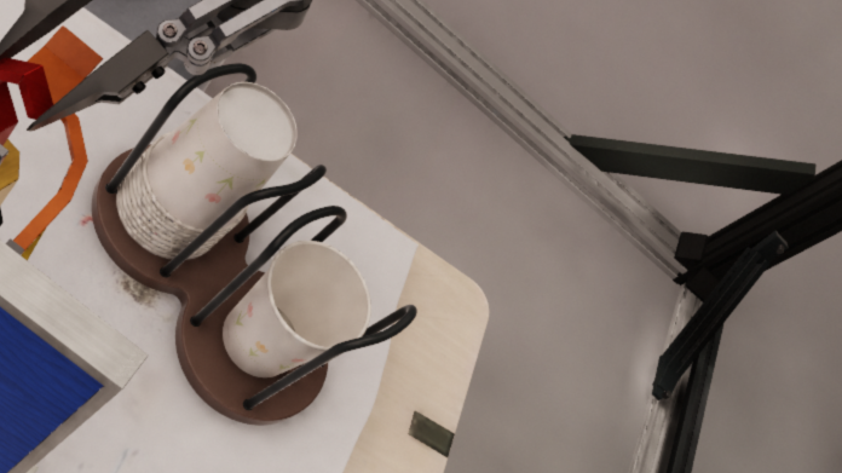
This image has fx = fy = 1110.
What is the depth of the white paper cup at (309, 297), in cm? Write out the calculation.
Real size ≈ 9.9 cm
Opposite edges: (222, 338), (361, 273)
Apparent size = √((361 - 222)² + (338 - 273)²) = 153 px
Depth = focal length · real size / apparent size = 1110 · 9.9 / 153 = 71.8 cm
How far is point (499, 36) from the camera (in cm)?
213.2
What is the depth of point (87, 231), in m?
0.705
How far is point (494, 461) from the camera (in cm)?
167.3
